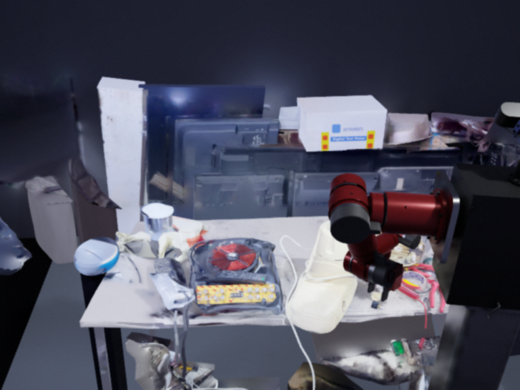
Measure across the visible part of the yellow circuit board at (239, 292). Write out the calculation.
Real span ≈ 27.5 cm
Endpoints: (197, 294), (274, 292)
Span in the image = √((274 − 197)² + (294 − 292)²) = 77 px
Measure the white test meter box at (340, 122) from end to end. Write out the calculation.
Real span ≈ 53.3 cm
Endpoints: (300, 124), (385, 121)
Span in the image = √((385 − 300)² + (124 − 121)²) = 85 px
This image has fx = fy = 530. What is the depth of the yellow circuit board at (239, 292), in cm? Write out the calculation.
Depth = focal length × real span ÷ span in the image = 530 × 27.5 ÷ 77 = 189.3 cm
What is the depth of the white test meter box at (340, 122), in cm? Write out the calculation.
Depth = focal length × real span ÷ span in the image = 530 × 53.3 ÷ 85 = 332.3 cm
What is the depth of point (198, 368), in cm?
207.6
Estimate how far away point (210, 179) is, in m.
3.164
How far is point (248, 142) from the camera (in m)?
3.375
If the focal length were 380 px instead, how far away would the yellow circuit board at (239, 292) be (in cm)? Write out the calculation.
Depth = focal length × real span ÷ span in the image = 380 × 27.5 ÷ 77 = 135.7 cm
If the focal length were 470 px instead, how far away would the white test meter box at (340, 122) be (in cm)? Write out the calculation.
Depth = focal length × real span ÷ span in the image = 470 × 53.3 ÷ 85 = 294.7 cm
